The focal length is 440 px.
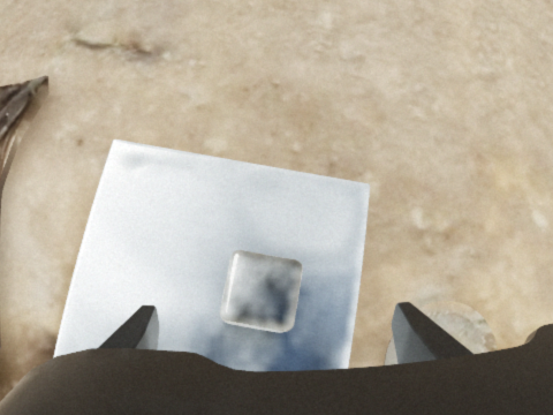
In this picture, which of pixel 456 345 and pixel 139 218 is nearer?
pixel 456 345

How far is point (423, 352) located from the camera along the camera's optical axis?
11.0 centimetres

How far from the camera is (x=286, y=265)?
15.9 cm

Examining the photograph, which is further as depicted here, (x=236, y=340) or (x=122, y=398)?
(x=236, y=340)

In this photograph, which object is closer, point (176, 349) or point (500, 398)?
point (500, 398)

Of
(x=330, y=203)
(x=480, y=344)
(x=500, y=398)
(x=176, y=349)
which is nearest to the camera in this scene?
(x=500, y=398)

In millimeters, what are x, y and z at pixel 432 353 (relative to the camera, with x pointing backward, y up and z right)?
(-105, -38, 40)

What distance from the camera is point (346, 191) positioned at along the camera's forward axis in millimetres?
212

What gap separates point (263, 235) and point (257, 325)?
57mm

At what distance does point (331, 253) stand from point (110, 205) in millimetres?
107

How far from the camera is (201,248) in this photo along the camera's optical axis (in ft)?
0.651

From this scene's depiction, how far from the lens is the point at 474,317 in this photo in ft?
0.825

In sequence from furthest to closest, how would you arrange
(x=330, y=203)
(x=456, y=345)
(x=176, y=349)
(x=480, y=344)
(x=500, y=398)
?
1. (x=480, y=344)
2. (x=330, y=203)
3. (x=176, y=349)
4. (x=456, y=345)
5. (x=500, y=398)

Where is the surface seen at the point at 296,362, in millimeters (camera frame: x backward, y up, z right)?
(-186, -69, 9)

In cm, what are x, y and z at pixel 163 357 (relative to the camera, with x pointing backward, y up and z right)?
(-2.1, -0.8, -0.6)

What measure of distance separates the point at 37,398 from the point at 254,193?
0.192 m

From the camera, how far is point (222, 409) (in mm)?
17

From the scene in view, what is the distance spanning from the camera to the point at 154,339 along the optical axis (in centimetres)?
12.4

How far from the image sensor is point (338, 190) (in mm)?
212

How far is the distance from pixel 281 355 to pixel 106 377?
0.178 m

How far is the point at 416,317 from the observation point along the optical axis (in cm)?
12.1

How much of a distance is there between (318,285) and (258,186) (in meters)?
0.055
